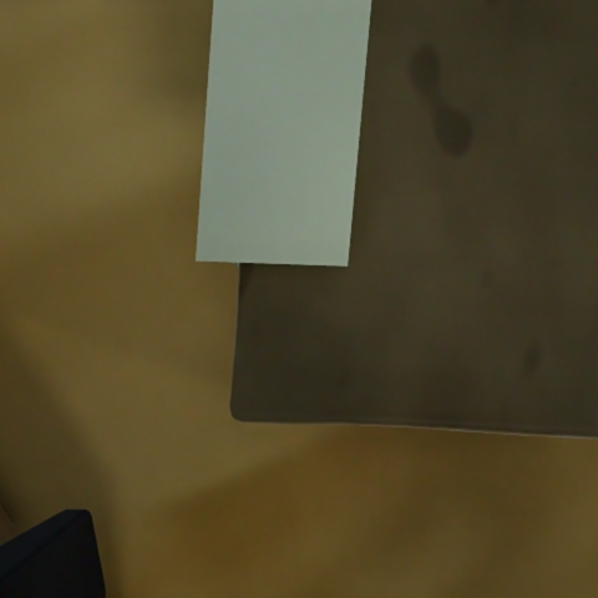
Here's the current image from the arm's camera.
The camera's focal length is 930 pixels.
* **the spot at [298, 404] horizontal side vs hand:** left
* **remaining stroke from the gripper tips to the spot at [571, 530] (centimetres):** 9.6
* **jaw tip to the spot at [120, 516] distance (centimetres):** 14.6
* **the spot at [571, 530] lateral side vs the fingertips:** right
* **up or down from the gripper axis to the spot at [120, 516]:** down
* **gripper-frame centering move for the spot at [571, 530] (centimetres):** right: 3.2; down: 7.8
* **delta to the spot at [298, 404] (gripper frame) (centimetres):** left: 2.6; down: 1.0; forward: 4.7
